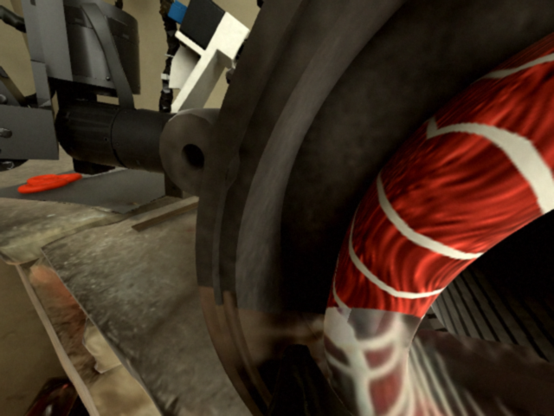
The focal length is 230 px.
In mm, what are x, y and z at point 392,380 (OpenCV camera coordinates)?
(30, 46, 60)

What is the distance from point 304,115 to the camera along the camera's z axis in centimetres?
6.1

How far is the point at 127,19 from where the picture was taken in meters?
0.184

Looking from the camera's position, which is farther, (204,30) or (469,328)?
(204,30)

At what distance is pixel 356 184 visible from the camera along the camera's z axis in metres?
0.079

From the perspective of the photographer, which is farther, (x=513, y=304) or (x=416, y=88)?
(x=513, y=304)

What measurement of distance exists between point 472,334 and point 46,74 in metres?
0.299

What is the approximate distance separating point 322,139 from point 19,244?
0.440 metres

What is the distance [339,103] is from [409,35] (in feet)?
0.076

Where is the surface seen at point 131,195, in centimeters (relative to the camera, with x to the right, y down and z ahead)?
(-27.6, -2.4, 43.4)

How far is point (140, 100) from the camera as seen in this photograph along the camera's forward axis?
1175 mm

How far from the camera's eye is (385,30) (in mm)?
62

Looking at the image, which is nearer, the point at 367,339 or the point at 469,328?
the point at 367,339

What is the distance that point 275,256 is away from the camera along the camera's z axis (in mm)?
94

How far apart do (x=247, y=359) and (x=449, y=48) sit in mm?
107

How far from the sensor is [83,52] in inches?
6.80

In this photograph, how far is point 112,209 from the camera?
0.380 metres

